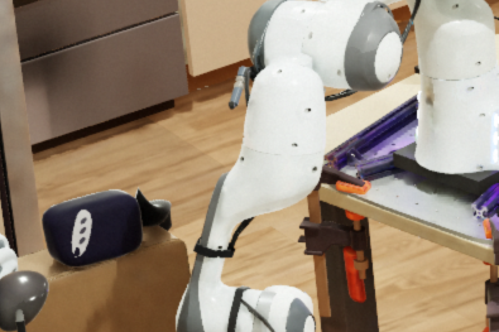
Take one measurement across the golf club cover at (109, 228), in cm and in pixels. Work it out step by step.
True size ~ 10.0 cm
Opposite edges: (99, 192), (117, 257)
Apparent size = sqrt((117 - 99)**2 + (257 - 192)**2) = 67 px
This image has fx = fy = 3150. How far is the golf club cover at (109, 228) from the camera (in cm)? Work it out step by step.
Distance from the camera = focal length * true size / apparent size = 3150 * 10.0 / 67 = 470.1 cm
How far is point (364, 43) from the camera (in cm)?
416.2
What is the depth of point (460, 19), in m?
4.45
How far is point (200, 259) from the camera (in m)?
4.29
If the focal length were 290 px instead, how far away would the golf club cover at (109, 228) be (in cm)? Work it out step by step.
Distance from the camera = focal length * true size / apparent size = 290 * 10.0 / 67 = 43.3 cm
